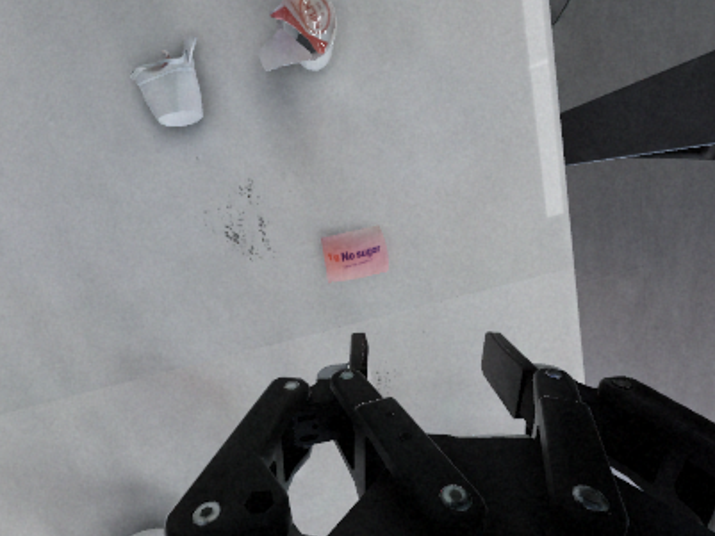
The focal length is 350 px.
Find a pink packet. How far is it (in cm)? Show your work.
Location: (359, 251)
Endpoints: (324, 261), (386, 247)
Size in pixels = √((386 − 324)² + (261 − 247)²) = 64 px
True size ≈ 4.7 cm
Depth = focal length × true size / size in pixels = 350 × 4.7 / 64 = 25.7 cm
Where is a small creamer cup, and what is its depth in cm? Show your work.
Location: (312, 24)
Endpoints: (278, 25), (333, 39)
Size in pixels = √((333 − 278)² + (39 − 25)²) = 57 px
True size ≈ 3.1 cm
Depth = focal length × true size / size in pixels = 350 × 3.1 / 57 = 19.0 cm
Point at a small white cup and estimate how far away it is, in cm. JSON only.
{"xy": [180, 93], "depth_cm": 20.9}
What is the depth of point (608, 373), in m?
1.232
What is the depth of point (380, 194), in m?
0.245
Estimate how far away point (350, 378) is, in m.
0.117
